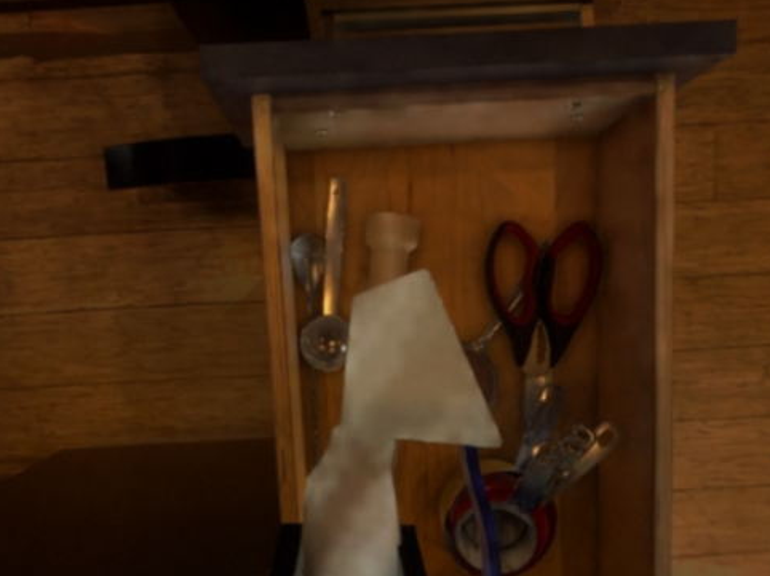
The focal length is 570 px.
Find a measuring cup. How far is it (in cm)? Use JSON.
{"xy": [542, 468], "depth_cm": 40.6}
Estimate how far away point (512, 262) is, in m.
0.456
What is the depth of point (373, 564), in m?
0.173
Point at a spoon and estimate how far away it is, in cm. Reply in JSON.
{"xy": [307, 252], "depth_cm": 44.7}
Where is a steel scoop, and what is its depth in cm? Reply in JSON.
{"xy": [323, 339], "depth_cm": 45.9}
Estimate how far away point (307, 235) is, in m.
0.438
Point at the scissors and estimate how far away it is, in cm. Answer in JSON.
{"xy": [529, 319], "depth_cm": 44.6}
